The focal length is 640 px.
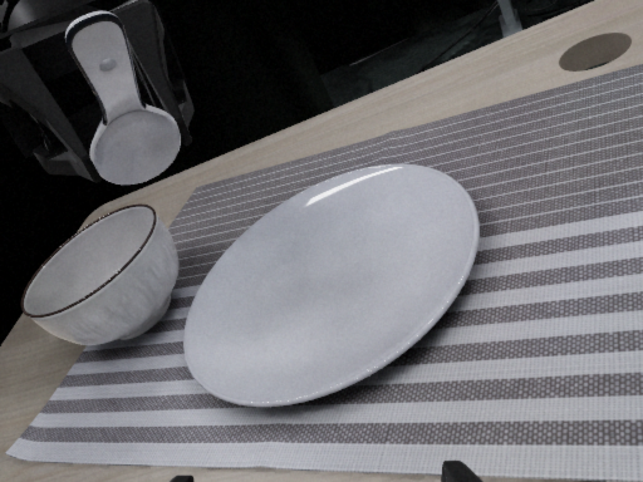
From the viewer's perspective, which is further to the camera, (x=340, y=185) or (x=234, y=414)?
(x=340, y=185)

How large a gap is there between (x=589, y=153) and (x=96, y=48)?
0.980ft

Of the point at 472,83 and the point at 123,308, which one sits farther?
the point at 472,83

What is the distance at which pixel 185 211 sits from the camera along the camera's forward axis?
23.97 inches

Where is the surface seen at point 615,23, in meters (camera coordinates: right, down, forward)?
(0.227, -0.168, 0.491)

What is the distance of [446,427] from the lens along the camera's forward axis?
11.29 inches

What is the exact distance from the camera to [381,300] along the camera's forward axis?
362 mm

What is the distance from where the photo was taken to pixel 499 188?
1.313 feet

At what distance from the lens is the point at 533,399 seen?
0.907 ft

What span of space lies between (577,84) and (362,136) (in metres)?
0.18

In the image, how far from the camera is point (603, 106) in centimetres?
41.3

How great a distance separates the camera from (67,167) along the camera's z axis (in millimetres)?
313

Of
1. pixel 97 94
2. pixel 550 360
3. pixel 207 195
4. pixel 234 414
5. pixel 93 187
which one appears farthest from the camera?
pixel 93 187

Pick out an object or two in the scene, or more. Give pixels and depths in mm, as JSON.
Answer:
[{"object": "white ceramic spoon", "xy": [129, 127], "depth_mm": 283}, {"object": "white plate", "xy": [386, 254], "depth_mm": 391}, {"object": "white bowl", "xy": [93, 267], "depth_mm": 518}]

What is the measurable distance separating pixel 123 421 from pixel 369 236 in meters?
0.20

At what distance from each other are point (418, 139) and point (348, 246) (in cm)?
12.8

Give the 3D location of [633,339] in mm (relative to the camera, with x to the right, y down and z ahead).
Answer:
(135, 43, 275)

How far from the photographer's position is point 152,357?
0.45 meters
